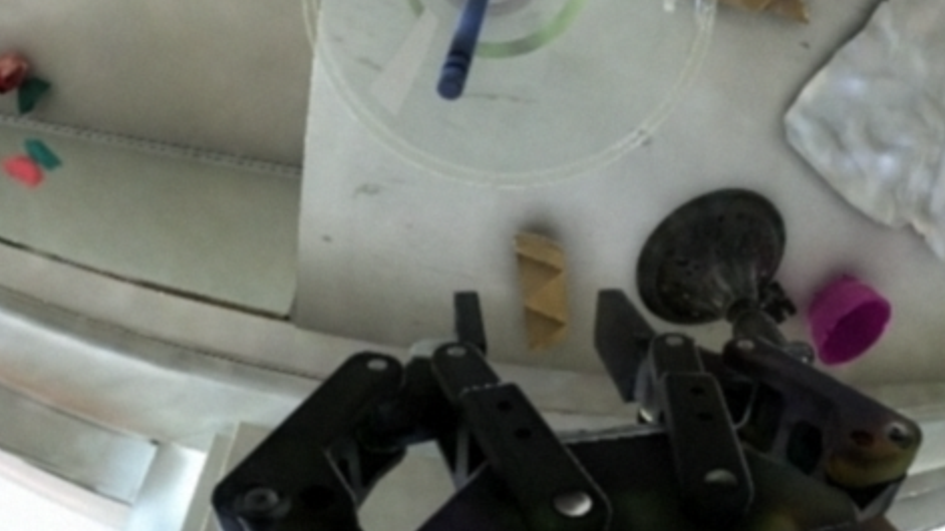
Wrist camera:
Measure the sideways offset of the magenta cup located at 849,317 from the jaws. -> 25.1 centimeters to the right
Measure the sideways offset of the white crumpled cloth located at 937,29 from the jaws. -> 23.8 centimeters to the right
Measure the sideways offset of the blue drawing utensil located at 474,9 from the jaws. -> 2.0 centimeters to the left
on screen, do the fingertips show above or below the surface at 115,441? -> above
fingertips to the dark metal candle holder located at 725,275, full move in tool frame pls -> 11.4 centimeters to the right, then 1.9 centimeters down, then 7.3 centimeters forward
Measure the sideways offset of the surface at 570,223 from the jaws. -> 3.5 centimeters to the right
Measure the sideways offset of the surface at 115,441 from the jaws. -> 22.9 centimeters to the left
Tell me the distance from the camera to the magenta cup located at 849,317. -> 29.3 centimeters
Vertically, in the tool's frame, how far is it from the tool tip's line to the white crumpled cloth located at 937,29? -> 12.0 centimeters up
